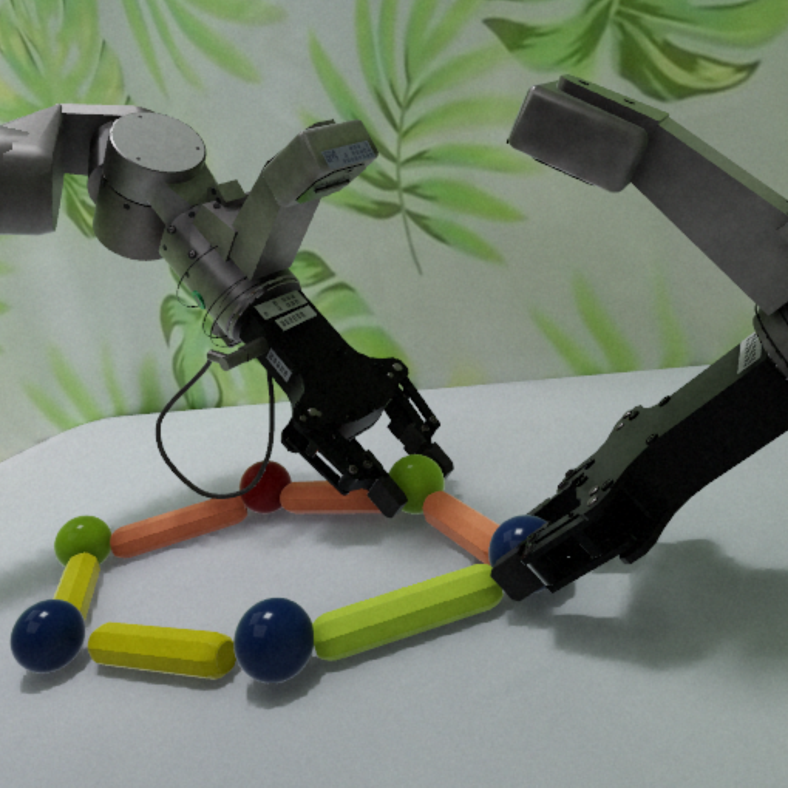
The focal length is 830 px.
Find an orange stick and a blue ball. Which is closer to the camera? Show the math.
Orange stick: at (163, 524), depth ≈ 52.5 cm
Blue ball: at (271, 648), depth ≈ 34.0 cm
Compare the depths: 34.0 < 52.5
Answer: blue ball
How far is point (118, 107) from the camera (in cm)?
56.5
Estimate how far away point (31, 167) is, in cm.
50.7
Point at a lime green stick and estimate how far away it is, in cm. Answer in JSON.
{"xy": [433, 595], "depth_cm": 36.1}
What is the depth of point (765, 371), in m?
0.294
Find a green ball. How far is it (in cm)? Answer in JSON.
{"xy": [91, 535], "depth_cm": 51.2}
